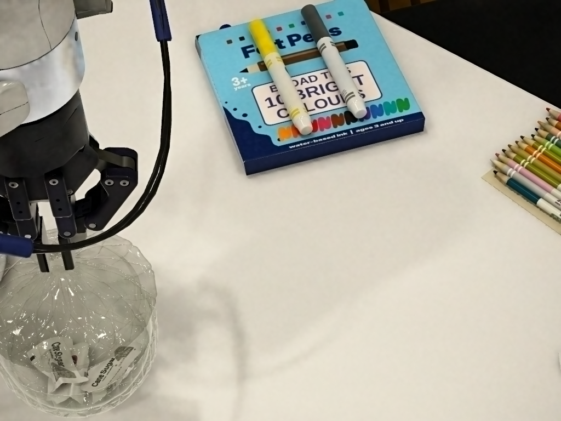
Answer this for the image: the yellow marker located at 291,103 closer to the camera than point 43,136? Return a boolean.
False
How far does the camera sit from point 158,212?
1.26 m.
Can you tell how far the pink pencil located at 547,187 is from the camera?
1.26 m.
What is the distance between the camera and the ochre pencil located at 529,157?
1.28 m.
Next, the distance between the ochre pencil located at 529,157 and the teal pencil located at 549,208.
0.06 m.
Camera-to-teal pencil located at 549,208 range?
1.24 m.
